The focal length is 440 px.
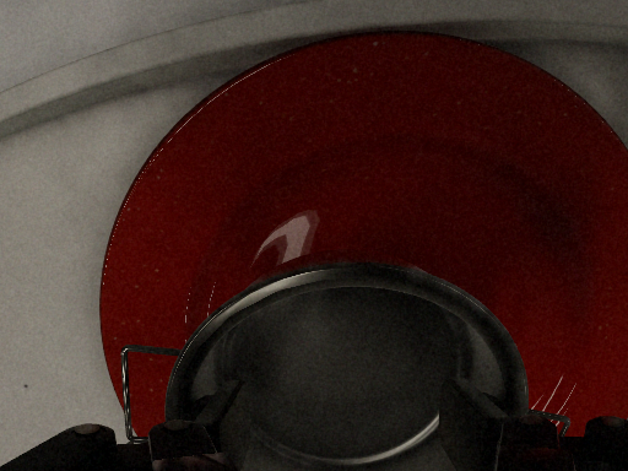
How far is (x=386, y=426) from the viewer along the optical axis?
0.476ft

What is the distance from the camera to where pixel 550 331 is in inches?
7.22

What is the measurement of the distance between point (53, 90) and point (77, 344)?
12.5 centimetres

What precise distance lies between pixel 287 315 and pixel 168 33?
4.09 inches

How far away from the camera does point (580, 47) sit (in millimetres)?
154

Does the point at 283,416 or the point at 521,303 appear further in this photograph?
the point at 521,303

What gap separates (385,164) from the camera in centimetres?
16.8

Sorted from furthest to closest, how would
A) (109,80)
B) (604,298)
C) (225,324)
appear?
(604,298), (109,80), (225,324)

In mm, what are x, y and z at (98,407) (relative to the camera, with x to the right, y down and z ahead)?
(-118, 91, 207)

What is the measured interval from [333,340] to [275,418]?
0.037m

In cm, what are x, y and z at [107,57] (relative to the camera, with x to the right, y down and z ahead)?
(-7.4, -6.6, 13.9)

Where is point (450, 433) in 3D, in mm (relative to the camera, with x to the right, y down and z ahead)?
(38, 55, 110)

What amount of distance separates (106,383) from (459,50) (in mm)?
220

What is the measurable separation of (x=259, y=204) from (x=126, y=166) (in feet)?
0.201

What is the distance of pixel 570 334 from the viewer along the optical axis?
0.181m

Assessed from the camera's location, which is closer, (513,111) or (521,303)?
(513,111)

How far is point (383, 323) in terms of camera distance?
0.135m

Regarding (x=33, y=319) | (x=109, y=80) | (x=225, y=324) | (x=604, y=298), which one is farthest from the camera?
(x=33, y=319)

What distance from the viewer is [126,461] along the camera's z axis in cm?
7.3

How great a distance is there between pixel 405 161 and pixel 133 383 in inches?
5.89

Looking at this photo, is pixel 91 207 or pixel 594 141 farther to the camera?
pixel 91 207

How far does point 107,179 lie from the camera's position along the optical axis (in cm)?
17.7

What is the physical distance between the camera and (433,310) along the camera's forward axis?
13.4 centimetres
